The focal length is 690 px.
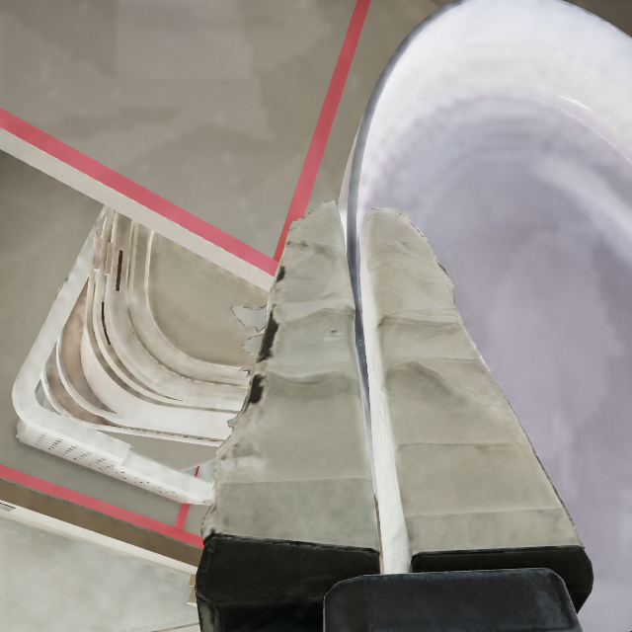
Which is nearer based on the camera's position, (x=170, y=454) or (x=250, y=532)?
(x=250, y=532)

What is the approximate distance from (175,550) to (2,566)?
0.171m

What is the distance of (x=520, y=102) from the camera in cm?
20.3

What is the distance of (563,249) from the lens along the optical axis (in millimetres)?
193

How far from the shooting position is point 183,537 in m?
0.705

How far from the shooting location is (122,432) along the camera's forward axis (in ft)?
1.737

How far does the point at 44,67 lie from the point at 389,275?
26.2 centimetres

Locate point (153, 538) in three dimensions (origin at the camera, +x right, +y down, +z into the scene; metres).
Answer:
(-0.151, 0.206, 0.643)

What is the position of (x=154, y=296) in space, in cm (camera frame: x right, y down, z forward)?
(-9.7, -1.2, 41.5)

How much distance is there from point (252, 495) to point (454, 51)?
14.3 cm

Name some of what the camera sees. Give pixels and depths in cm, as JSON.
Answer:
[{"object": "white basket", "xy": [194, 490], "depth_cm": 51.8}]

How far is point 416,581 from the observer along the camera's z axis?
2.44 inches

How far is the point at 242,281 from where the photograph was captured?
447 millimetres

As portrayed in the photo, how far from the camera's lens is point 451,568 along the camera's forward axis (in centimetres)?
6.5

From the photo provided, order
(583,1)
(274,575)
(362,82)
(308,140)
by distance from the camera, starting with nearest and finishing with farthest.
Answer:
(274,575), (308,140), (362,82), (583,1)

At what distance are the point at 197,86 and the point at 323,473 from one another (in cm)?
31.0

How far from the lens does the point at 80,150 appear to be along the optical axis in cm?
30.3

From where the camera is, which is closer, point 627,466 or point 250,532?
point 250,532
